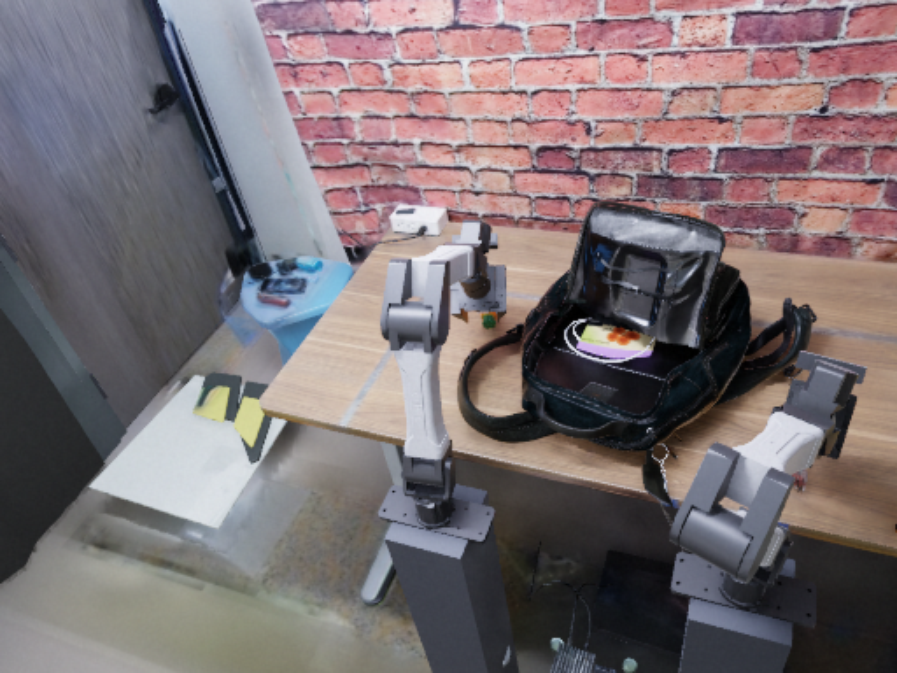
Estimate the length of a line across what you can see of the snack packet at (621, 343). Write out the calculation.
Actual size: about 13.6 cm
Opposite edges: (583, 333), (651, 352)
Apparent size = sqrt((651 - 583)^2 + (352 - 333)^2) = 71 px
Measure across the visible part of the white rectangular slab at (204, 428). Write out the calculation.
Actual size: about 56.2 cm
Opposite edges: (154, 508), (238, 375)
Apparent size = sqrt((238 - 154)^2 + (508 - 375)^2) = 157 px
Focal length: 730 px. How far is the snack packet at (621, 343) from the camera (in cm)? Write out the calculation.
Depth = focal length * actual size / apparent size = 730 * 13.6 / 71 = 139.8 cm
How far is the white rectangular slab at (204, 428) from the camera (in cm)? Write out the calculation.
Depth = focal length * actual size / apparent size = 730 * 56.2 / 157 = 261.3 cm
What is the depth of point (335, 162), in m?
1.931
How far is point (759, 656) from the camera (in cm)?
106.9
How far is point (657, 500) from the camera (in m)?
1.241
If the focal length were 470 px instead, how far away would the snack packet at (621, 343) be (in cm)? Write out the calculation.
Depth = focal length * actual size / apparent size = 470 * 13.6 / 71 = 90.0 cm
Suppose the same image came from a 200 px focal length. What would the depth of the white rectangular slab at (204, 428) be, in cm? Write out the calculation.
Depth = focal length * actual size / apparent size = 200 * 56.2 / 157 = 71.6 cm
